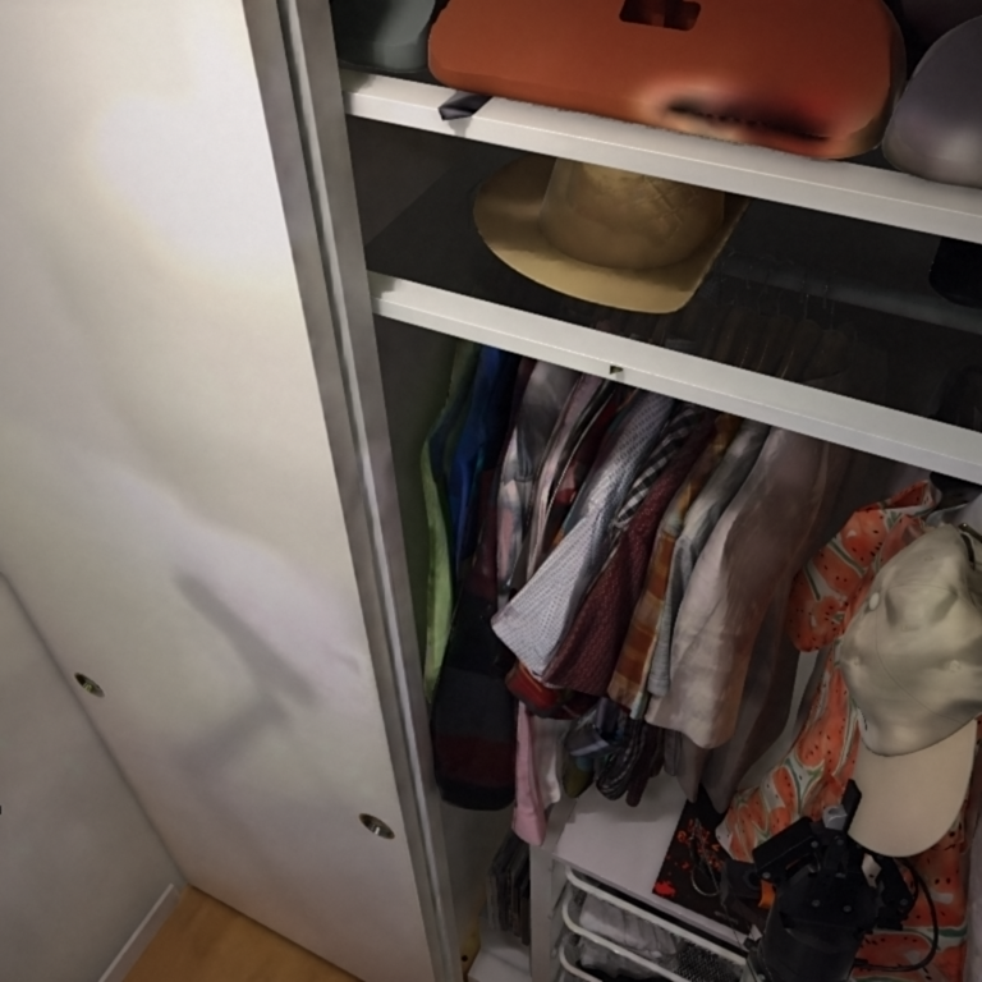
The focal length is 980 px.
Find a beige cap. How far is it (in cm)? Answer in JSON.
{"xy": [928, 711], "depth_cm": 69.4}
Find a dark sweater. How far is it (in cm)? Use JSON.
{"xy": [472, 728], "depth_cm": 137.4}
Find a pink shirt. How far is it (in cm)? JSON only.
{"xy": [537, 799], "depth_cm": 144.0}
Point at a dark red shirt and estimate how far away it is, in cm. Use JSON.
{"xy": [623, 570], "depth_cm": 106.4}
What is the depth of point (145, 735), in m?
1.78
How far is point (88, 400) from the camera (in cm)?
107.4
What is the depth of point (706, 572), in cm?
104.2
